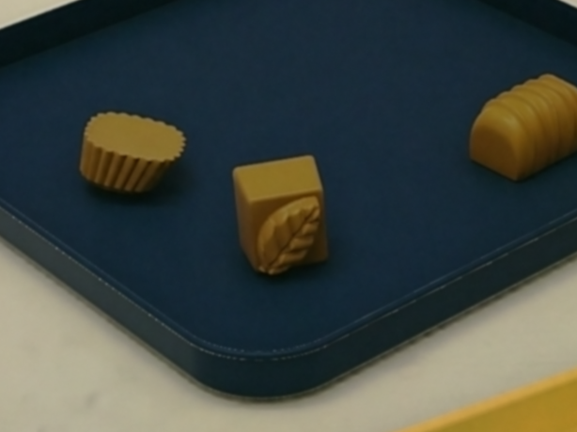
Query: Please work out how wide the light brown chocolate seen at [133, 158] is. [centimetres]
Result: 2.4 cm
